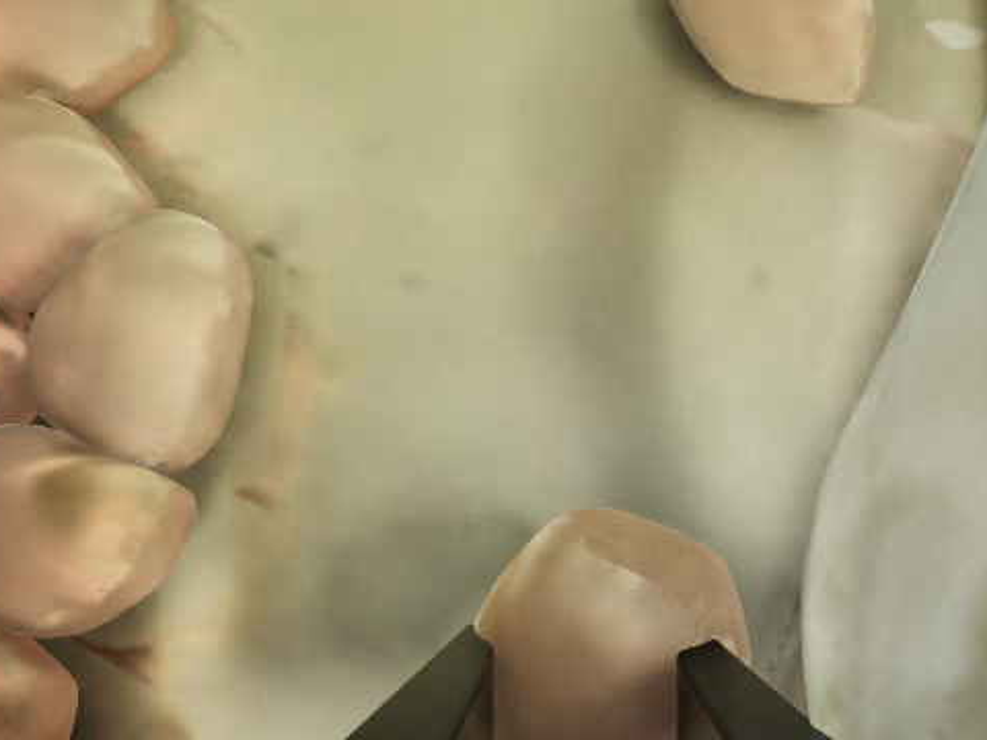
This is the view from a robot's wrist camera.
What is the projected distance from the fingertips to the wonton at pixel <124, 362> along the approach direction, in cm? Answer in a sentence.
Ignoring sideways offset, the wonton at pixel <124, 362> is ahead of the fingertips along the approach axis by 2.0 cm.
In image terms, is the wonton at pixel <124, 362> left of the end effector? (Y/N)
Y
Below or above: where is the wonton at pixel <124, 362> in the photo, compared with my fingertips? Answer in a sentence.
The wonton at pixel <124, 362> appears above the fingertips in the photo.
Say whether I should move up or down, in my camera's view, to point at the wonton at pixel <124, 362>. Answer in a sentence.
Going by the hand-eye camera, the hand must shift toward the wonton at pixel <124, 362> up.
